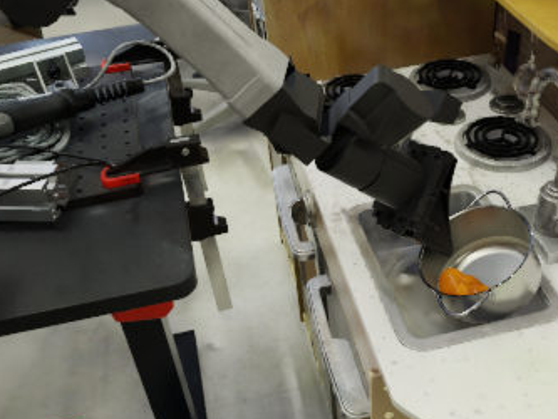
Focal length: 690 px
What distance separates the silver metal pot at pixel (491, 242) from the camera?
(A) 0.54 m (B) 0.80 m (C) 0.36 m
(B) 0.80 m
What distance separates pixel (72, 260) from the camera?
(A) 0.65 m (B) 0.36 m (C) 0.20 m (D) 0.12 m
(A) 0.65 m
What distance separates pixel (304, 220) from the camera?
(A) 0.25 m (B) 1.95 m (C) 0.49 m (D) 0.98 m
(D) 0.98 m
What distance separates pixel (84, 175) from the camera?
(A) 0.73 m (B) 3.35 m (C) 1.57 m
(A) 0.73 m
